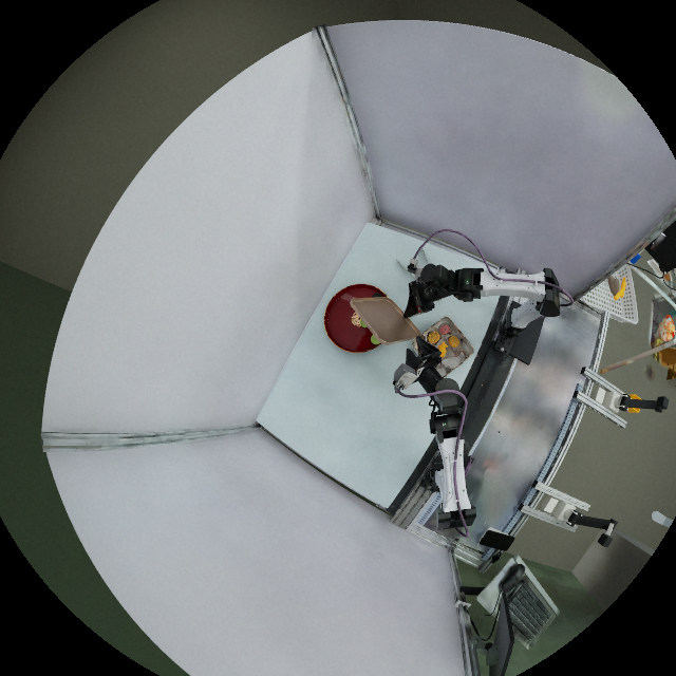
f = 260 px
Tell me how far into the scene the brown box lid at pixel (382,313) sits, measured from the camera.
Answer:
823 mm.
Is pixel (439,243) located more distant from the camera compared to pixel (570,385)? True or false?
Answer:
True.
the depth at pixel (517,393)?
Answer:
867 mm.
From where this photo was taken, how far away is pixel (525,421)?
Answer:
830 mm.
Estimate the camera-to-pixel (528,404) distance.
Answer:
842 mm.
